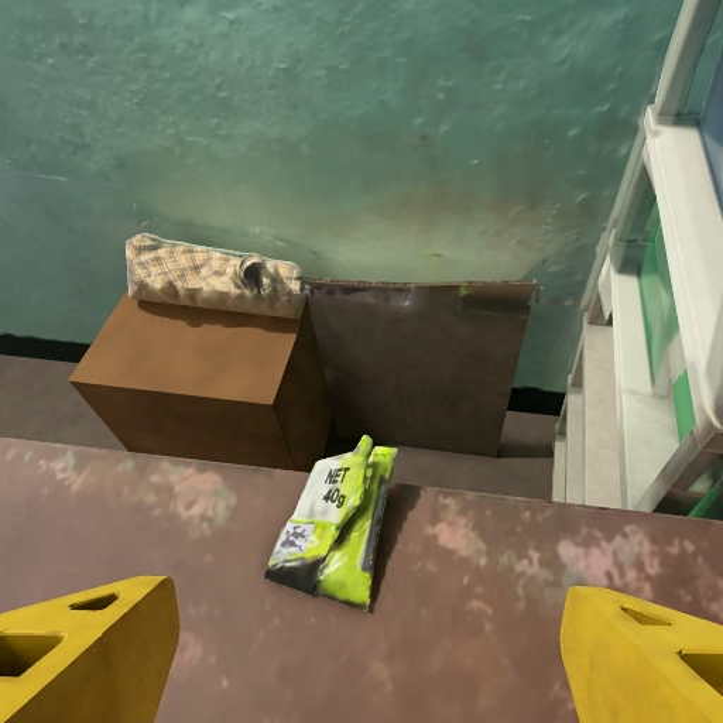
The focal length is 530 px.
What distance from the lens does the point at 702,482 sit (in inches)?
13.87

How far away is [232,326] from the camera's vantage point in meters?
0.886

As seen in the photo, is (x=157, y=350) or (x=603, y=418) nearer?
(x=603, y=418)

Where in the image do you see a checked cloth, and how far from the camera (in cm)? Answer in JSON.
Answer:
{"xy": [280, 291], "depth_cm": 79.5}

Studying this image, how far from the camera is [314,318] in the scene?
855 millimetres

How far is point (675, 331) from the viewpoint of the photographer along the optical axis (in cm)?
51.6

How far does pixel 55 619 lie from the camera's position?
73mm

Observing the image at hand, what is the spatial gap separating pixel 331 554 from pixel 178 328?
2.190ft

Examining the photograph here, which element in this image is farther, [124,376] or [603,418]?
[124,376]

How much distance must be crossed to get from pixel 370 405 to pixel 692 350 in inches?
27.85

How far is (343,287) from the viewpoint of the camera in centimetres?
78.8

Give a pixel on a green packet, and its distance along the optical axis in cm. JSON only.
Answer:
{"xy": [300, 566], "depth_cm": 31.1}

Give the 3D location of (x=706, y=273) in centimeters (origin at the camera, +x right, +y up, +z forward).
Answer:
(25.2, 6.5, 38.9)

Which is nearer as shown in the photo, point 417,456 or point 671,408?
point 671,408

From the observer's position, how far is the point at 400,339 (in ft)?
2.813

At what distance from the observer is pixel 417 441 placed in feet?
3.598

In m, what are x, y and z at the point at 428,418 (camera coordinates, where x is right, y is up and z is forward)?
(0.129, -0.110, 1.023)

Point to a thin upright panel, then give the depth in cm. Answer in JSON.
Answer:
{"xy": [383, 384], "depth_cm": 96.4}

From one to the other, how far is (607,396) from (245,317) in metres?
0.571

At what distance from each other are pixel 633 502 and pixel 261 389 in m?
0.522
